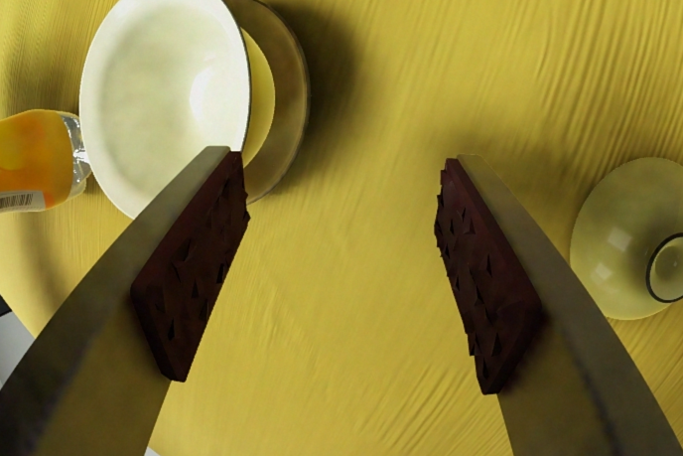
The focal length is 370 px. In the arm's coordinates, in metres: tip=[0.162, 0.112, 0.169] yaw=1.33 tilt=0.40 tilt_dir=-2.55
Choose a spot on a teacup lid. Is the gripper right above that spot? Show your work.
Teacup lid: at (634, 225)
Going straight down, the gripper lands at: (407, 152)
Gap right in the image ~ 0.095 m
Gap up in the image ~ -0.017 m
Image right, in the arm's axes = (cos(yaw), sin(yaw)) = (cos(1.33), sin(1.33)) = (0.238, 0.971)
Image up, in the arm's axes = (-sin(yaw), cos(yaw)) = (-0.971, 0.238)
Move = gap right * image right + gap up * image up = 0.095 * (0.238, 0.971) + (-0.017) * (-0.971, 0.238) = (0.039, 0.088) m
Target = tip + move = (0.162, 0.112) + (0.039, 0.088) = (0.201, 0.200) m
Length of the move = sqrt(0.039**2 + 0.088**2) = 0.096 m
Lined up (within 0.02 m)? 0.096 >= 0.02, so no
